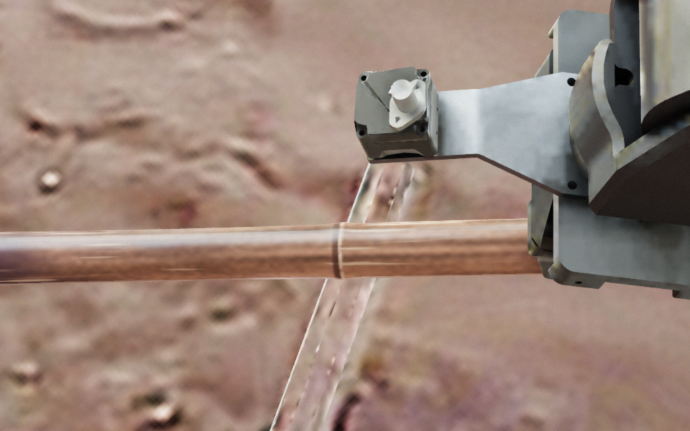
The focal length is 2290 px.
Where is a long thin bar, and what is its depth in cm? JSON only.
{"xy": [317, 354], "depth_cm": 96.9}
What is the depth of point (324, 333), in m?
0.97
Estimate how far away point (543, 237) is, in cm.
80.8
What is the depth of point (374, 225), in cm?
90.1
